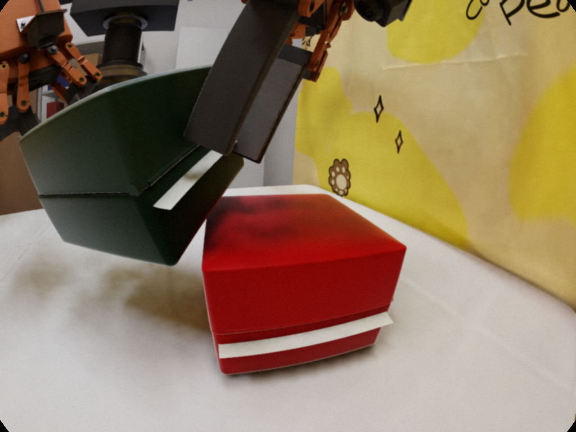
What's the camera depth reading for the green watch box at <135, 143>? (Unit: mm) 67
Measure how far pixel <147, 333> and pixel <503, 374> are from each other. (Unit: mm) 256
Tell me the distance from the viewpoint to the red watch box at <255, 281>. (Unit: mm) 96
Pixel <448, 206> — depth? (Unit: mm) 306
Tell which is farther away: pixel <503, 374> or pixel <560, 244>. pixel <560, 244>
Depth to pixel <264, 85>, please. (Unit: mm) 127
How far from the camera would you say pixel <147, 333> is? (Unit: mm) 136
